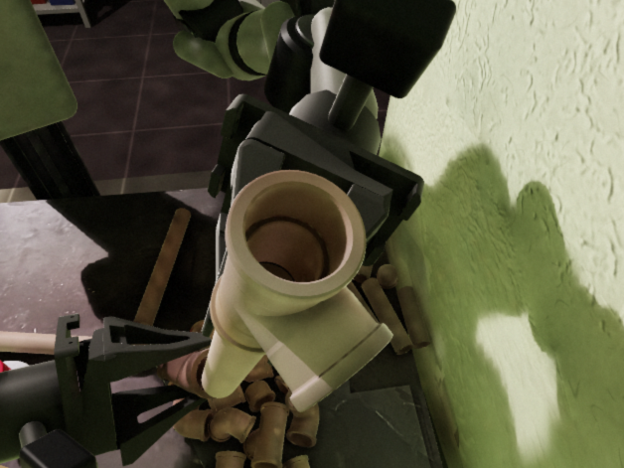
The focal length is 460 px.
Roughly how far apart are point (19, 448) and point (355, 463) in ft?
1.259

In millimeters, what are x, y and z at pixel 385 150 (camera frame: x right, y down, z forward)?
(121, -138, 758)

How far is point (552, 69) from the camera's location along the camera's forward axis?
331 mm

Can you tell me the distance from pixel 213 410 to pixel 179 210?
13.59 inches

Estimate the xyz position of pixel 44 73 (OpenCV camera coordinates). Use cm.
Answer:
(-35.1, -21.1, 60.5)

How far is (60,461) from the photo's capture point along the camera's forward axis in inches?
9.36

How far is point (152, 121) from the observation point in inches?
83.56

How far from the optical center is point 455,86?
48.4cm

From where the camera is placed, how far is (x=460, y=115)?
481 millimetres

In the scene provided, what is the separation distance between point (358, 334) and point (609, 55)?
267mm

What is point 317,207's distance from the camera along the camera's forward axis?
0.414 feet

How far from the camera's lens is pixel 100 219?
80.3cm

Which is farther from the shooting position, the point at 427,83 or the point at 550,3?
the point at 427,83

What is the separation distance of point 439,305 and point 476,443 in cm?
16.5

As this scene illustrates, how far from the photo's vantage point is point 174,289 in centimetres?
71.5

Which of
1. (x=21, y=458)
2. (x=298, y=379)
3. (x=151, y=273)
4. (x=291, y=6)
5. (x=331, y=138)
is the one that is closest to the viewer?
(x=298, y=379)

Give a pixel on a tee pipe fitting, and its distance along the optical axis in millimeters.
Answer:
[314, 324], 124 millimeters

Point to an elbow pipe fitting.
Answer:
(240, 427)

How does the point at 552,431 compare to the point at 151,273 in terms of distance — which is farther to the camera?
the point at 151,273
